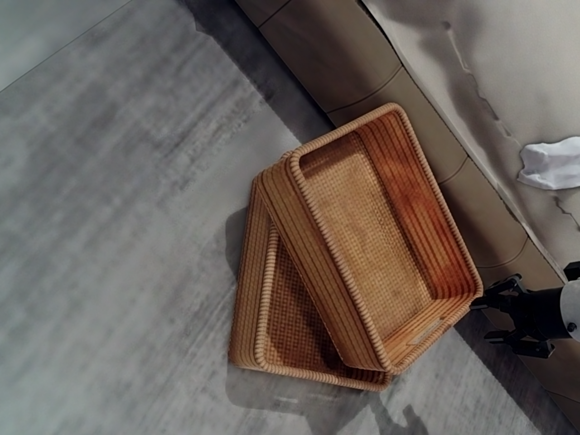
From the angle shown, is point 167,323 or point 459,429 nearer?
point 167,323

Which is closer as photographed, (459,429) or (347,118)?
(347,118)

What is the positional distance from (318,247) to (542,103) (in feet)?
1.666

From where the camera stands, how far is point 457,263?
1.159 meters

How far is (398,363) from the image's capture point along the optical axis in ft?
3.310

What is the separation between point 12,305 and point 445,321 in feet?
2.314

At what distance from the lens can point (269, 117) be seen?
1.261m

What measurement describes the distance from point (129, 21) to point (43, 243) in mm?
443

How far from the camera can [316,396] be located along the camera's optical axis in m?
1.180

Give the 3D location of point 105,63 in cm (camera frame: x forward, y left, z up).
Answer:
(107.7, 32.3, 27.0)

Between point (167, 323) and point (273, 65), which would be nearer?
point (167, 323)

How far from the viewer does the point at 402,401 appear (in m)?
1.301

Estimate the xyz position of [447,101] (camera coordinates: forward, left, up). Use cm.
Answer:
(118.2, -30.4, 22.3)

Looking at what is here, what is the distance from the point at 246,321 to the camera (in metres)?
1.055

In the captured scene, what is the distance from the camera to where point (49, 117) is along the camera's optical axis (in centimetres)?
99.8

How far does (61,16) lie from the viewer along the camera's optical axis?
1.058 meters

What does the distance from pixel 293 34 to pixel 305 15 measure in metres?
0.062

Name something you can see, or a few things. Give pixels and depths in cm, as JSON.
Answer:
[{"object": "white shirt", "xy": [551, 162], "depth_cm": 115.1}, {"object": "brown rectangular rattan basket", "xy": [396, 235], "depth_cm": 121.0}]
